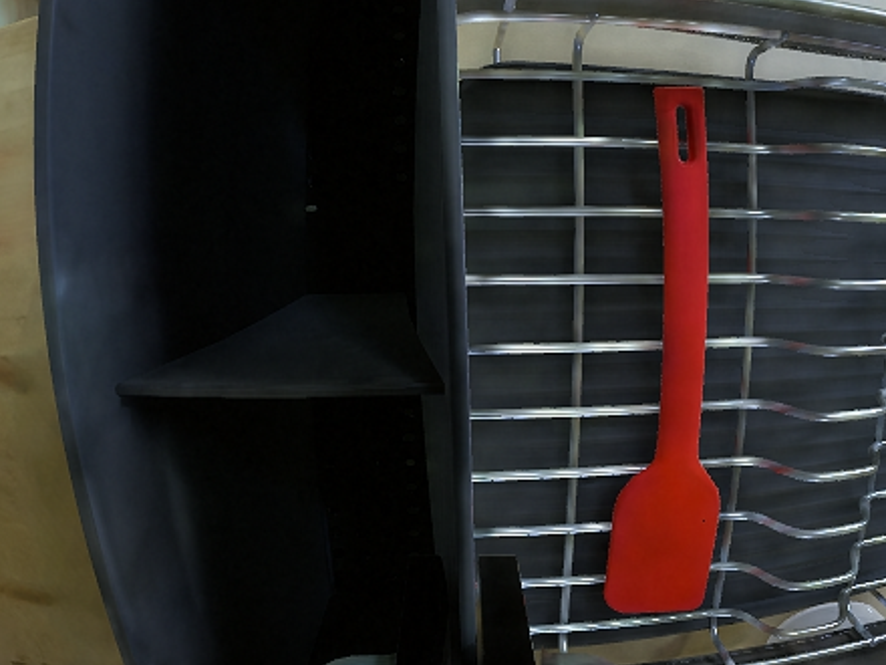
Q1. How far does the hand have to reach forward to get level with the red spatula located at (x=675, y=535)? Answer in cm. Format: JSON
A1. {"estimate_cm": 17.4}

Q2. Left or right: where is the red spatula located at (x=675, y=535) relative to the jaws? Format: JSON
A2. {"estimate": "right"}

